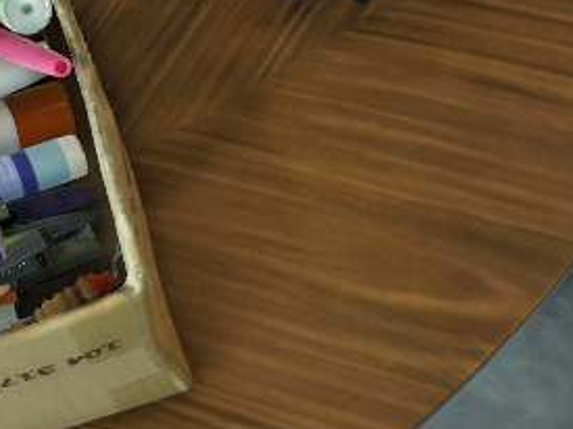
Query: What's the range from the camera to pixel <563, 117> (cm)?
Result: 73.0 centimetres
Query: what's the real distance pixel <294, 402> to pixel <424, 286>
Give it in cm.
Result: 6.8 centimetres
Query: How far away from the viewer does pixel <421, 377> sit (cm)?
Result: 68.9 centimetres
